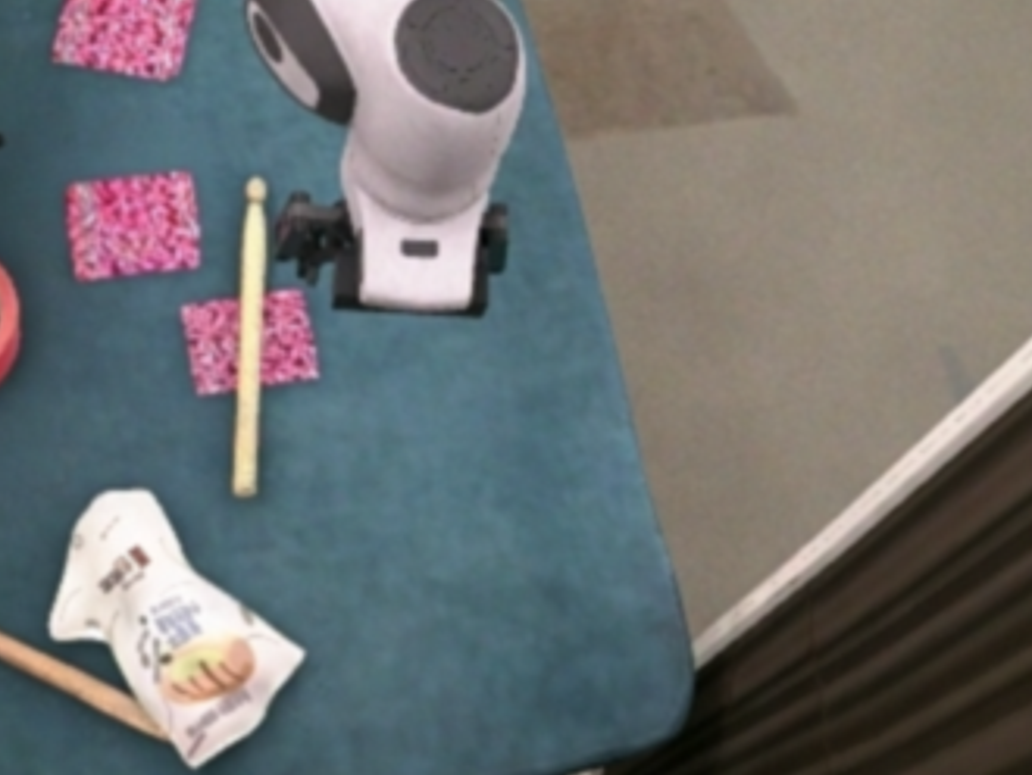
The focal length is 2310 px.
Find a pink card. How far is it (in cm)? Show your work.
Location: (207, 357)
Opposite edges: (210, 303), (221, 377)
Size in the image = sqrt((221 - 210)**2 + (377 - 303)**2) = 75 px
Real size ~ 5.4 cm
Depth = focal length * real size / size in the image = 2310 * 5.4 / 75 = 166.3 cm
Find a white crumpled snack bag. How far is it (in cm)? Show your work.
Location: (217, 664)
Opposite edges: (72, 534), (259, 721)
Size in the image = sqrt((259 - 72)**2 + (721 - 534)**2) = 264 px
Real size ~ 17.2 cm
Depth = focal length * real size / size in the image = 2310 * 17.2 / 264 = 150.5 cm
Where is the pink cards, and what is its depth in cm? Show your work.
Location: (157, 232)
Opposite edges: (69, 233), (196, 218)
Size in the image = sqrt((196 - 69)**2 + (233 - 218)**2) = 128 px
Real size ~ 9.0 cm
Depth = focal length * real size / size in the image = 2310 * 9.0 / 128 = 162.4 cm
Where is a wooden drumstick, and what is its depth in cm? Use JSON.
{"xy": [107, 701], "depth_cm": 148.9}
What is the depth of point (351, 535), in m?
1.573
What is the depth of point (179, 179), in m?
1.660
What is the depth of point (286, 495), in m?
1.578
